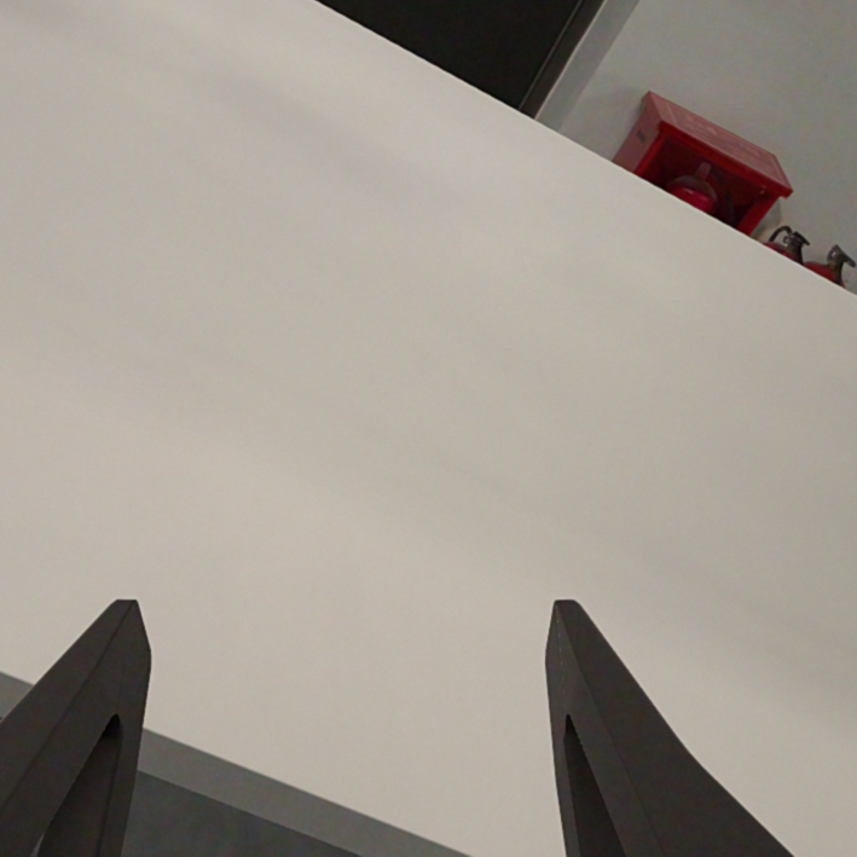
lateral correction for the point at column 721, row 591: right
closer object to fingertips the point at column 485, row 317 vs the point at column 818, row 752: the point at column 818, row 752
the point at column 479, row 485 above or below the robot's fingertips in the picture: above
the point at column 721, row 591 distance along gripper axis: 0.21m
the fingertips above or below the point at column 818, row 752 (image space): above
